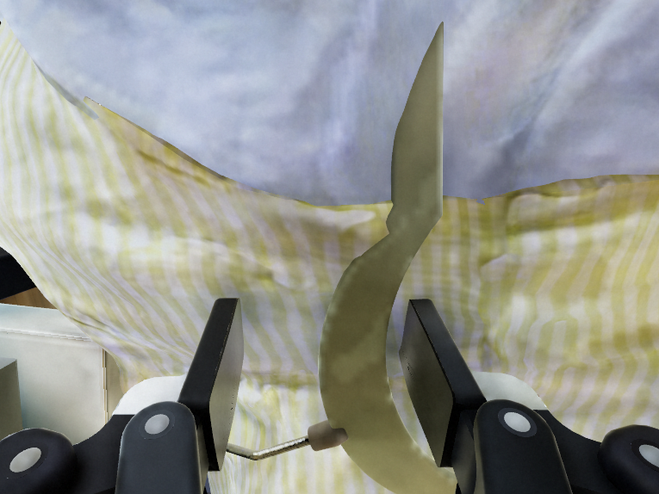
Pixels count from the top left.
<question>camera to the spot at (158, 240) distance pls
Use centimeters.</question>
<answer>about 10.3 cm</answer>
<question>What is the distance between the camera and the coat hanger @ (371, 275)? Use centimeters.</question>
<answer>about 9.6 cm</answer>
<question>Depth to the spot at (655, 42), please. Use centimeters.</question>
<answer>about 7.8 cm</answer>
